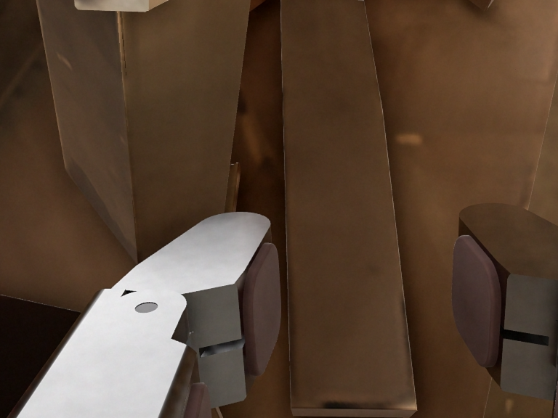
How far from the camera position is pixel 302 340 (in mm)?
239

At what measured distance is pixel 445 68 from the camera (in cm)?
29.6

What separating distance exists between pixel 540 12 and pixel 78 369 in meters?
0.245

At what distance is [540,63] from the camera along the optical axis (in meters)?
0.294

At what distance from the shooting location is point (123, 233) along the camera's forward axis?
0.236 meters

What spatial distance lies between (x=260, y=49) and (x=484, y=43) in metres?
0.092

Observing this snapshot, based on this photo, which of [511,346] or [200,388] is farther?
[511,346]

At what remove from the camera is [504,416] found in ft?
3.712

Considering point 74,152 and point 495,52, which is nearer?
point 74,152

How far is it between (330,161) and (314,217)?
0.072 feet

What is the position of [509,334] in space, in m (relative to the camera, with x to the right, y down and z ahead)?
(0.057, 0.031, 0.179)

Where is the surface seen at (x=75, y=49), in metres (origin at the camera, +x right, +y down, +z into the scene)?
(-0.052, -0.041, 0.192)

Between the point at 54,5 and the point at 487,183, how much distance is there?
16.7 cm

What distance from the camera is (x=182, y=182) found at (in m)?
0.219

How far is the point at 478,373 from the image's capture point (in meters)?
0.254

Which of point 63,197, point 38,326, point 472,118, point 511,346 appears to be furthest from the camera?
point 472,118

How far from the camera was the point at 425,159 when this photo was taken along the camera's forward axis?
0.283m

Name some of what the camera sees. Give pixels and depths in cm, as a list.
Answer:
- dark brown wood block (333, 279): 24.6 cm
